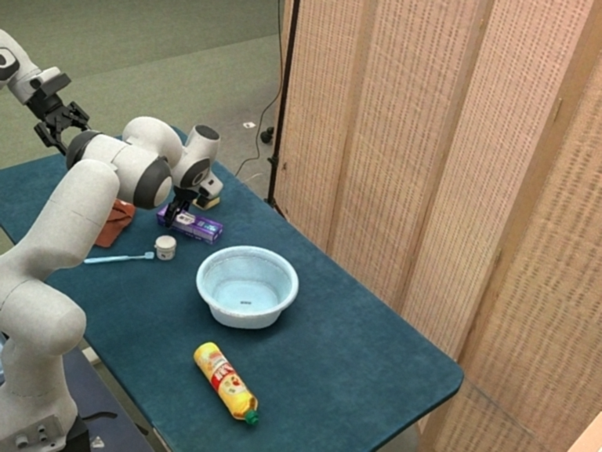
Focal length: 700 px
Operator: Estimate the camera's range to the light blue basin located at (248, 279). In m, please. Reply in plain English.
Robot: Its depth is about 1.90 m.
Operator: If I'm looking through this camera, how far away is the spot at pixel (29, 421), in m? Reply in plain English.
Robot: Estimated at 1.38 m.
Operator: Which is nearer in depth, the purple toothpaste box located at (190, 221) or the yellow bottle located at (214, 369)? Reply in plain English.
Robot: the yellow bottle
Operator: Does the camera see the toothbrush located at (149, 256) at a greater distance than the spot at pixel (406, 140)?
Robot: No.
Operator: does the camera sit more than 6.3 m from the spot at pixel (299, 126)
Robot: No.
